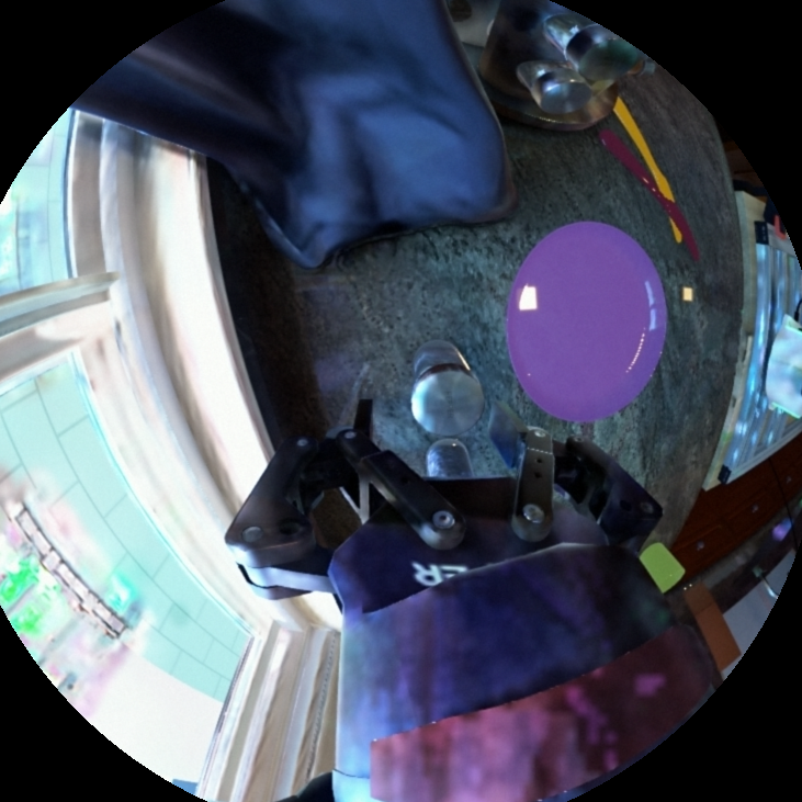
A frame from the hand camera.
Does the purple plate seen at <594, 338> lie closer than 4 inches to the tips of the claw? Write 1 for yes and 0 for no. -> 0
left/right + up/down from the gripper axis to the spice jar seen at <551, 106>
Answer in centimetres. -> Move the gripper 9.1 centimetres right and 21.9 centimetres up.
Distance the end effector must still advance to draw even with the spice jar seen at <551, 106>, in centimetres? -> Still 3.2 centimetres.
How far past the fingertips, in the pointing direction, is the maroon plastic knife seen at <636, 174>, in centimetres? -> Around 7.4 centimetres to go.
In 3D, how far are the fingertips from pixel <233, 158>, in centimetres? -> My estimate: 22.6 centimetres.
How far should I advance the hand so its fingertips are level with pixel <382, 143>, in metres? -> Estimated 0.071 metres.
